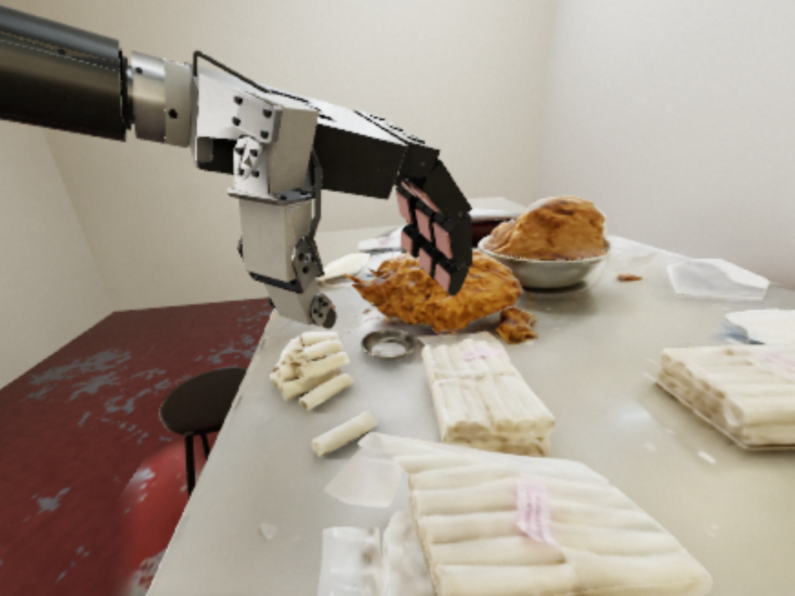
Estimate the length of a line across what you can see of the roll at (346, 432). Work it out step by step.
True size ~ 7.6 cm
Endpoints: (313, 450), (375, 417)
Apparent size = sqrt((375 - 313)**2 + (450 - 417)**2) = 70 px
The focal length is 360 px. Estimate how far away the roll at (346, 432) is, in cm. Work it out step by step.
Depth = focal length * true size / apparent size = 360 * 7.6 / 70 = 39.1 cm
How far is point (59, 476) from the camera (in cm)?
149.8
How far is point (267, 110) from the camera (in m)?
0.153
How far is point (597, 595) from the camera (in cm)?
18.4
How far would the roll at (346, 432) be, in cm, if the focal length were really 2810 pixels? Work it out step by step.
Depth = focal length * true size / apparent size = 2810 * 7.6 / 70 = 305.1 cm
